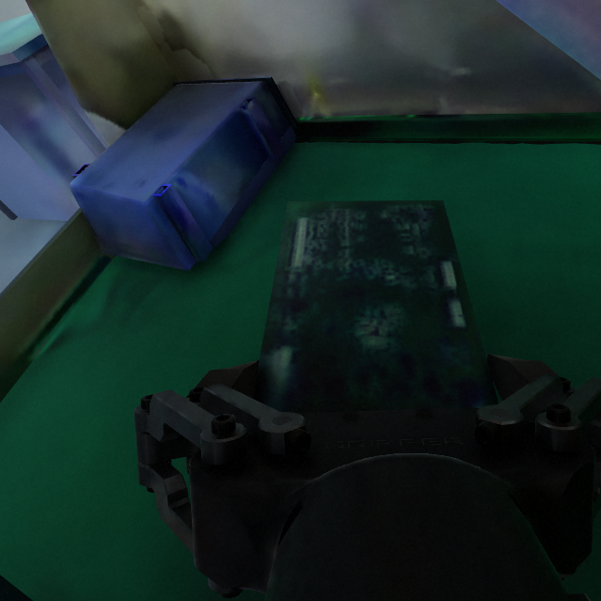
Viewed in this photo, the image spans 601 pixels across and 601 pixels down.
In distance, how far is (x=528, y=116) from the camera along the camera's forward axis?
0.387m

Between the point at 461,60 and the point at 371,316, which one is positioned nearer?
the point at 371,316

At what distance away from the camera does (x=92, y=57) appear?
515 millimetres

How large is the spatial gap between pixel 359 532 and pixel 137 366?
390 millimetres

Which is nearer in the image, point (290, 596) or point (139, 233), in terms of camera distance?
point (290, 596)

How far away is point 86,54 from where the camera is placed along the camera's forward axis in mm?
511

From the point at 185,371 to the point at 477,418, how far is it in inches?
12.50

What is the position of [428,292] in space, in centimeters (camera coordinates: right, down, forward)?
(6.5, -0.5, 24.6)

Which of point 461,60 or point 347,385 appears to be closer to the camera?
point 347,385

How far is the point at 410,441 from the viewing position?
4.73 inches

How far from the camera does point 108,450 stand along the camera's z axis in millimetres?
397

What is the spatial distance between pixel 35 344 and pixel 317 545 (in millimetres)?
494

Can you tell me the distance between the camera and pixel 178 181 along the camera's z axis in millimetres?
434

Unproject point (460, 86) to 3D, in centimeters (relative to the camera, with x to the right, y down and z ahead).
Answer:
(13.8, -18.5, 40.5)

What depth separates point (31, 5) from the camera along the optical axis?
0.482 meters

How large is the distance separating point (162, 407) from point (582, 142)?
37.0 centimetres

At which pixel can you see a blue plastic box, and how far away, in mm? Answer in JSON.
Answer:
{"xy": [179, 166], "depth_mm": 435}

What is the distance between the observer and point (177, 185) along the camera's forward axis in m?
0.434
